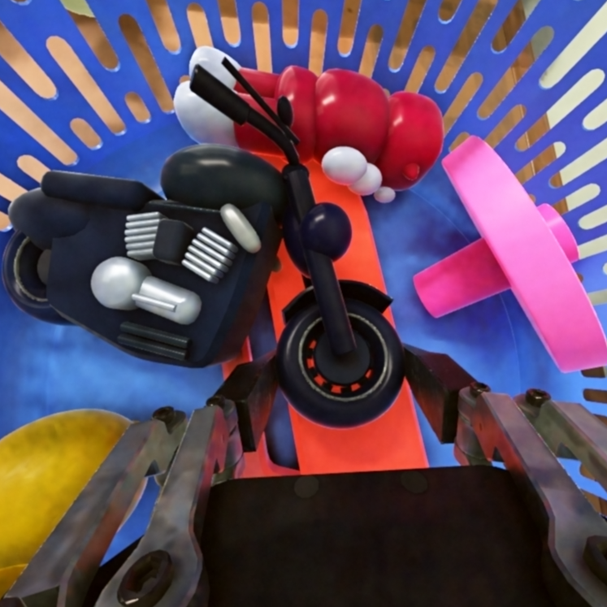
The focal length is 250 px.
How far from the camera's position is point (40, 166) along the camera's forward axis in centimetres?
19.2

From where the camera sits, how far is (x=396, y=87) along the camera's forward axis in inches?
6.74

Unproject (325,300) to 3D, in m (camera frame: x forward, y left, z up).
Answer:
(0.105, -0.011, 0.001)

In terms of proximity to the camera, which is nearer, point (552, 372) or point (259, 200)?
point (259, 200)

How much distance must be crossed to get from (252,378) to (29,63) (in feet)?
0.945

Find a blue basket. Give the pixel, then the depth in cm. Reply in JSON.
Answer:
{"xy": [513, 367], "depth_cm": 17.3}

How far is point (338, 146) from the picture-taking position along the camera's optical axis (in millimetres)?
144

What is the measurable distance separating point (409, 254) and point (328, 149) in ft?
0.313

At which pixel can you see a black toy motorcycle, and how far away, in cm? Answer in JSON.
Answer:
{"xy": [76, 233], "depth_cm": 12.8}

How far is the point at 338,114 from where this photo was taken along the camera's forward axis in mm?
134

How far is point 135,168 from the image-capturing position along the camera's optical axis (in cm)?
18.6

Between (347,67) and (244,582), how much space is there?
0.238 metres

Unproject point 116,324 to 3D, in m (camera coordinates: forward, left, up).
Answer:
(0.118, 0.081, -0.011)

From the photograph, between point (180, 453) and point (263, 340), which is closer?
point (180, 453)

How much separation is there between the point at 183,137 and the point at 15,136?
8.2cm

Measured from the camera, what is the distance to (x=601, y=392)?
178 millimetres

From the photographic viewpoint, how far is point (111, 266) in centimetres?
11.0

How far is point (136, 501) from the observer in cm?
10.8

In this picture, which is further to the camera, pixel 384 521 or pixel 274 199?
pixel 274 199
